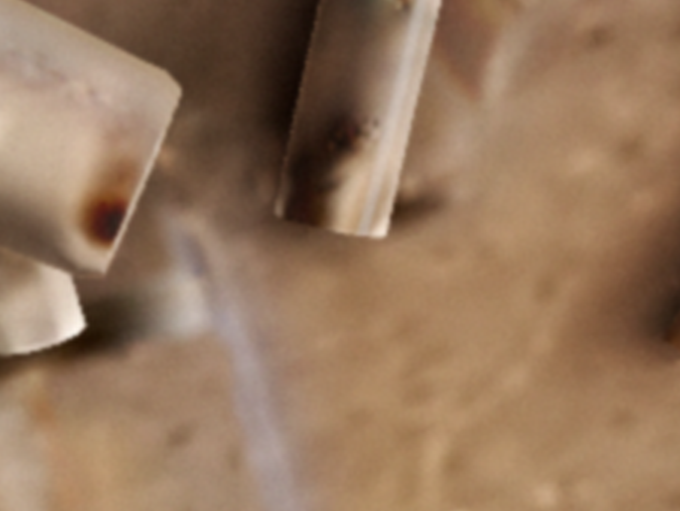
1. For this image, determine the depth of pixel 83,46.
The depth of pixel 83,46 is 0.125 m.
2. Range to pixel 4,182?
The depth of pixel 4,182 is 0.120 m.
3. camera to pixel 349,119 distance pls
The estimated depth of pixel 349,119 from the camera is 0.147 m.
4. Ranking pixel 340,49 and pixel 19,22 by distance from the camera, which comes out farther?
In terms of distance to the camera, between pixel 340,49 and pixel 19,22 the larger belongs to pixel 340,49.
